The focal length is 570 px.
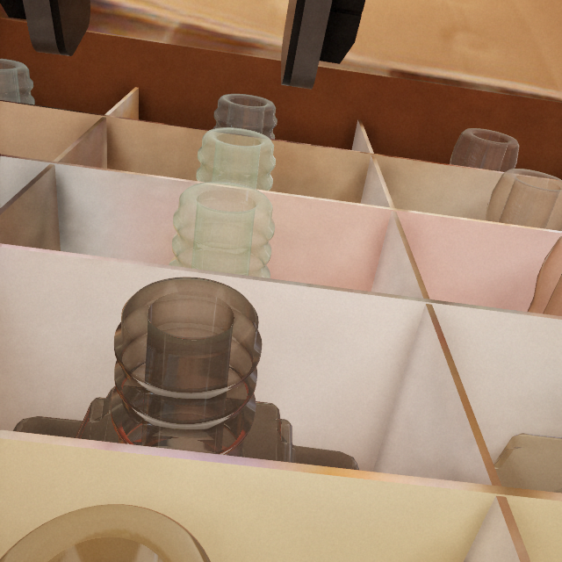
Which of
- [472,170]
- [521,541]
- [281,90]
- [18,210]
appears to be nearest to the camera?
[521,541]

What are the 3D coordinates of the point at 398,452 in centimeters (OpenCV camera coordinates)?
(2.9, 4.3, 14.2)

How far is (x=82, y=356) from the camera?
0.146 meters

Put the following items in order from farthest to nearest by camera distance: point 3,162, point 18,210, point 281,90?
point 281,90 > point 3,162 > point 18,210

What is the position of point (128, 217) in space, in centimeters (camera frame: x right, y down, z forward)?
(-5.0, -2.1, 18.5)

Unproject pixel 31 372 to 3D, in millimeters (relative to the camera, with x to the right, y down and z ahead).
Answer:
(-65, 24, 149)

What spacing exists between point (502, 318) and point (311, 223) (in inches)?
2.78

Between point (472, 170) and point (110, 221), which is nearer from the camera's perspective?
point (110, 221)

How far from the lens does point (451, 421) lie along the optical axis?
0.360ft

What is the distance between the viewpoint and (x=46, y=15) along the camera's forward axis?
0.110 meters

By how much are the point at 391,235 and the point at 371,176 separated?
2.11 inches

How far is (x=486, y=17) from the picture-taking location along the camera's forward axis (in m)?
0.324

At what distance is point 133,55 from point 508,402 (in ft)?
0.723

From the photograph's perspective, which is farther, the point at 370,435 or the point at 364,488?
the point at 370,435

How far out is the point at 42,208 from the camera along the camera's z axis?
0.171 metres

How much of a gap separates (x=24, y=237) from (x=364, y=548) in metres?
0.123

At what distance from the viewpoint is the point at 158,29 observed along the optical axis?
0.881 ft

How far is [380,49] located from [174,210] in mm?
161

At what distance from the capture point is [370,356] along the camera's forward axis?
0.144 metres

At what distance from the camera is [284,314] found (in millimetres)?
138

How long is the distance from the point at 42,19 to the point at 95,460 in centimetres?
8.4

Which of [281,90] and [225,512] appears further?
[281,90]

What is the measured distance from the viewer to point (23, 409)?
15.5cm
